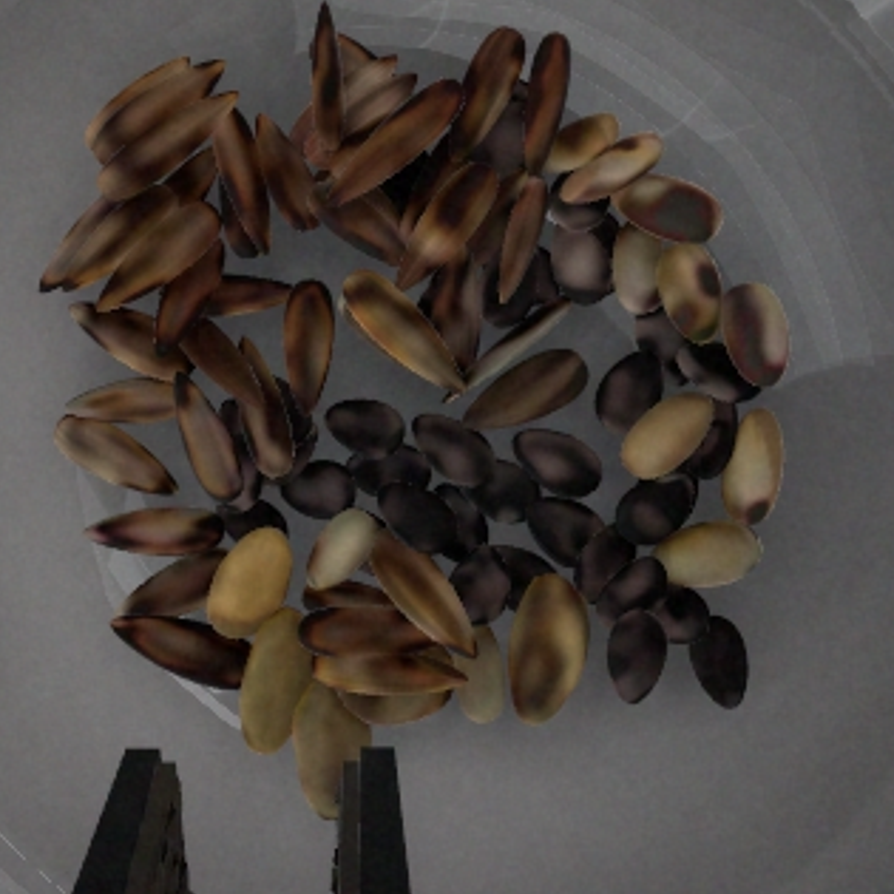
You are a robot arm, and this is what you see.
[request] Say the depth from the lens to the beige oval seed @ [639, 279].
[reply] 159 mm
